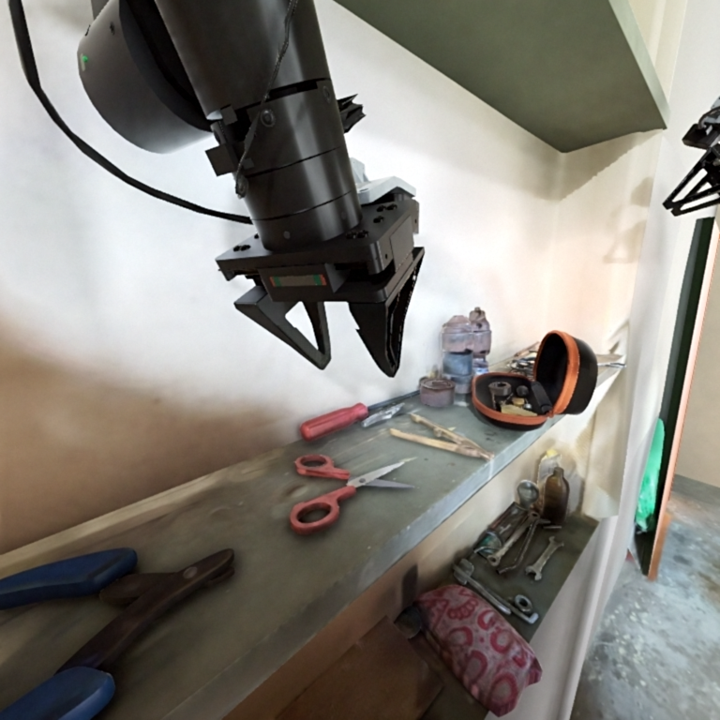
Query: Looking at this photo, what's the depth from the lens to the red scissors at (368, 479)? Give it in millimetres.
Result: 290 millimeters.
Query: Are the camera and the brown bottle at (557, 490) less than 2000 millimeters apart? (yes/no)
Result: Yes.
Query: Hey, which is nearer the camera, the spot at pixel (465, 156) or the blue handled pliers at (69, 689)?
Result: The blue handled pliers at (69, 689).
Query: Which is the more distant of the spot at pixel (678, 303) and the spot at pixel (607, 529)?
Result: The spot at pixel (678, 303).
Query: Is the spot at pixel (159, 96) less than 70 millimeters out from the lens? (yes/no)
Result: No.
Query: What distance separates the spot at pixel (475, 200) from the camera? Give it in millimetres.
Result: 536 millimeters.
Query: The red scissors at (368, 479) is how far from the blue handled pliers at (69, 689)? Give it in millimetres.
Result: 210 millimeters.
